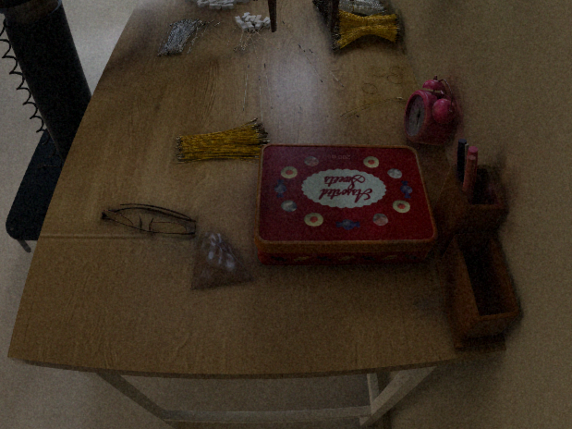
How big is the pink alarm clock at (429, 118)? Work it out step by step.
Actual span ≈ 9.7 cm
Endpoints: (429, 79), (429, 144)
Apparent span = 144 − 79 = 65 px
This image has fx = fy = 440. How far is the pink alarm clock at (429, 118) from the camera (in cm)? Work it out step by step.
Depth = focal length × actual span ÷ apparent span = 440 × 9.7 ÷ 65 = 65.7 cm
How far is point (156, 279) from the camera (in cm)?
51.2
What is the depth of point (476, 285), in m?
0.504
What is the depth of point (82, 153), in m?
0.650
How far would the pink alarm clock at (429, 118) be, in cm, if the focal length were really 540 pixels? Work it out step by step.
Depth = focal length × actual span ÷ apparent span = 540 × 9.7 ÷ 65 = 80.6 cm
